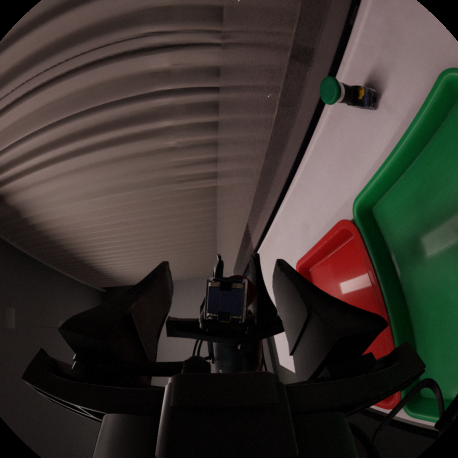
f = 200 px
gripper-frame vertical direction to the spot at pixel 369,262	Down
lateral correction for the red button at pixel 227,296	Right by 0.3 centimetres
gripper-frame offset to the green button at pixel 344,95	Right by 14.6 centimetres, then up by 14.5 centimetres, then forward by 12.2 centimetres
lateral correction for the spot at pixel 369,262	Right by 19.4 centimetres
